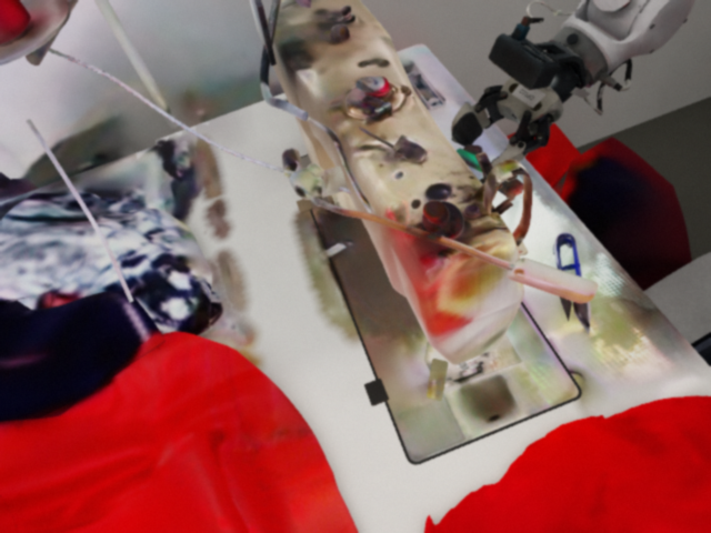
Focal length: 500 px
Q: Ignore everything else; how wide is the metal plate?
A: roughly 5.0 cm
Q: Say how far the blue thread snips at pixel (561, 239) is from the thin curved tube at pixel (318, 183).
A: roughly 30.5 cm
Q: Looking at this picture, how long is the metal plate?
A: roughly 8.8 cm
